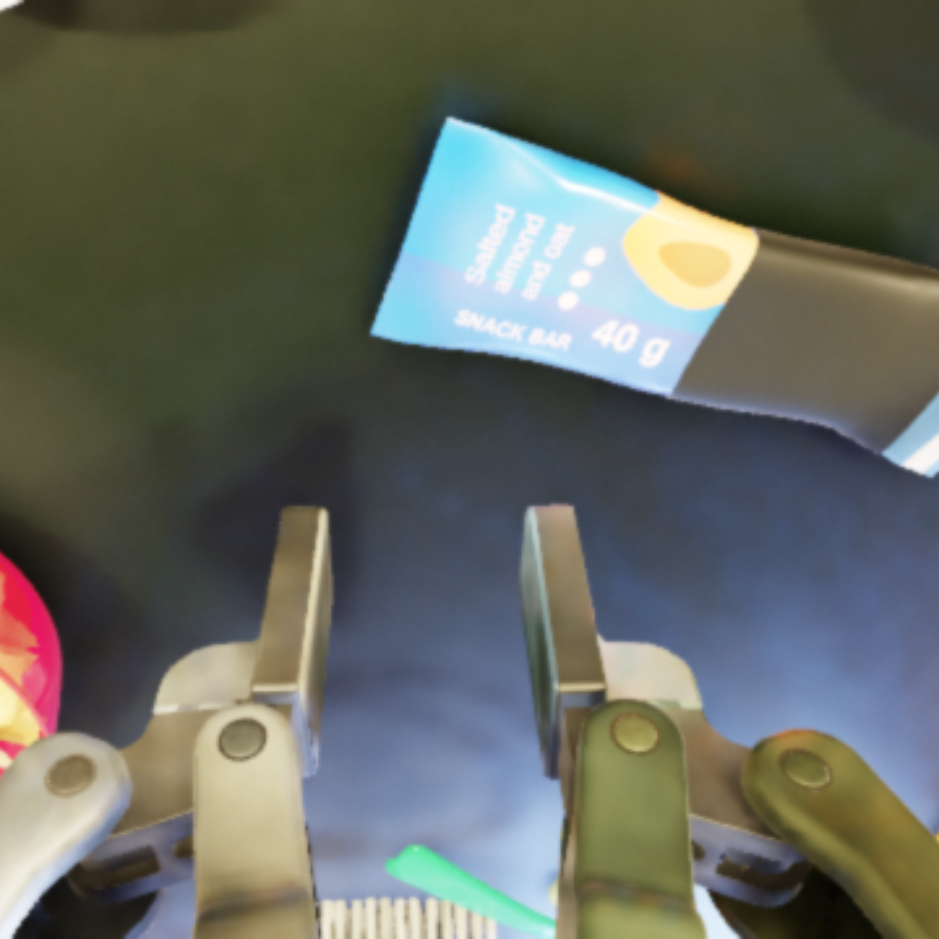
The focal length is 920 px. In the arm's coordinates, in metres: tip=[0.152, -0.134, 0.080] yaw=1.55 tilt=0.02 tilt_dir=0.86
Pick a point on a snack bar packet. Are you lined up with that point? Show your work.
Snack bar packet: pixel (835, 345)
Spot straight below the gripper: (410, 323)
Offset right in the picture ~ 0.093 m
Offset up in the picture ~ -0.003 m
Picture right, in the arm's axes = (cos(yaw), sin(yaw)) = (cos(1.55), sin(1.55)) = (0.021, 1.000)
Picture up, in the arm's axes = (-sin(yaw), cos(yaw)) = (-1.000, 0.021)
Move = offset right * picture right + offset up * picture up = 0.093 * (0.021, 1.000) + (-0.003) * (-1.000, 0.021) = (0.005, 0.093) m
Goal = tip + move = (0.152, -0.134) + (0.005, 0.093) = (0.157, -0.041) m
Length of the move = sqrt(0.005**2 + 0.093**2) = 0.093 m
Lined up (within 0.02 m)? 0.093 >= 0.02, so no
